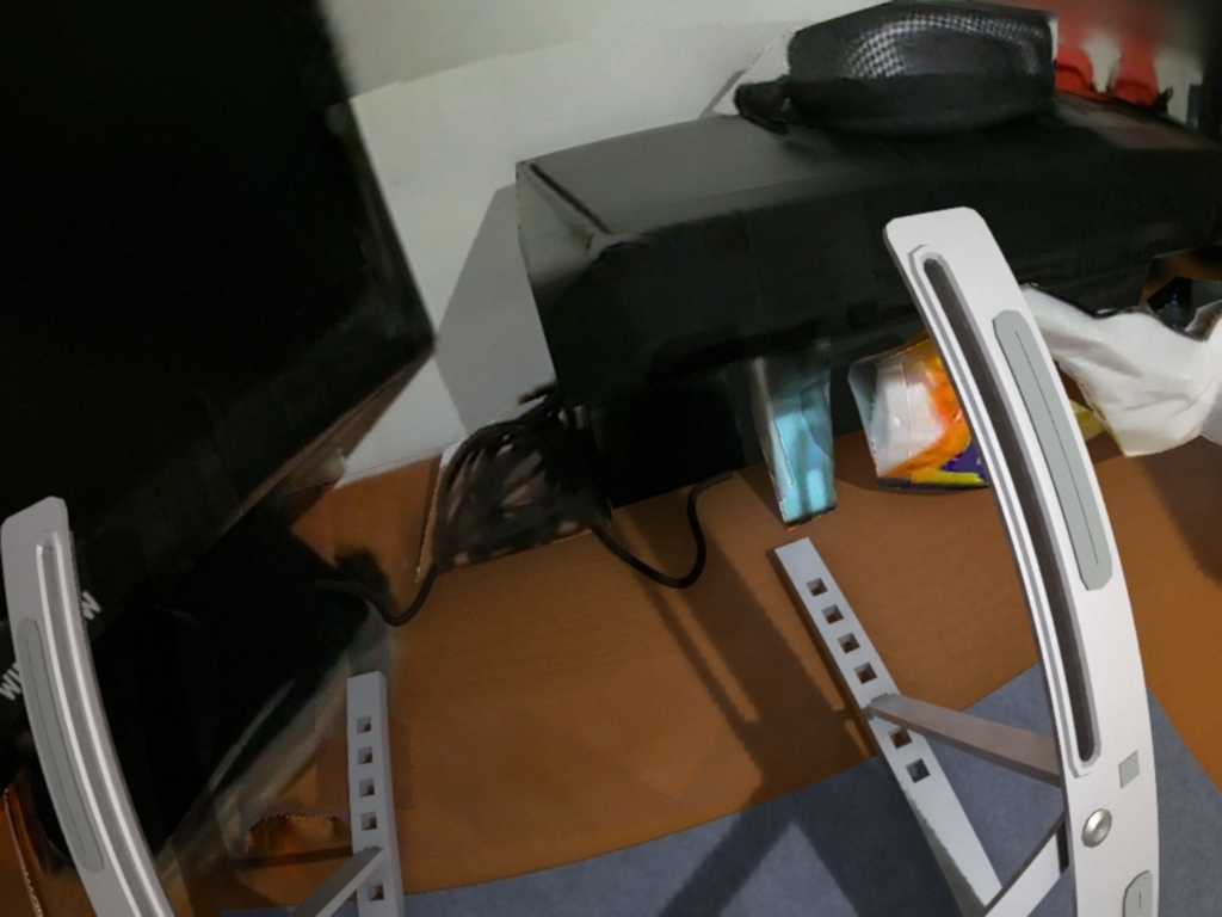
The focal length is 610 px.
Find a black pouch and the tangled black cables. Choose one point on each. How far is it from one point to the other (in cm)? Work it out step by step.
Black pouch: at (899, 54), depth ≈ 17.0 cm
Tangled black cables: at (550, 449), depth ≈ 25.4 cm
Offset across the image ≈ 19.1 cm
Depth offset = 25.4 - 17.0 = 8.4 cm
Straight-line distance = √(offset across the image² + depth offset²) = √(19.1² + 8.4²) = 20.9 cm
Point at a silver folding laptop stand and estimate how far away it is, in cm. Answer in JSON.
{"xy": [1090, 654], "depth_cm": 7.2}
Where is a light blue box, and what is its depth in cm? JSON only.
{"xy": [795, 399], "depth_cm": 23.1}
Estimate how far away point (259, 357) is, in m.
0.211
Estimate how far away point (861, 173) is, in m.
0.151
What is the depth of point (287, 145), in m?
0.190
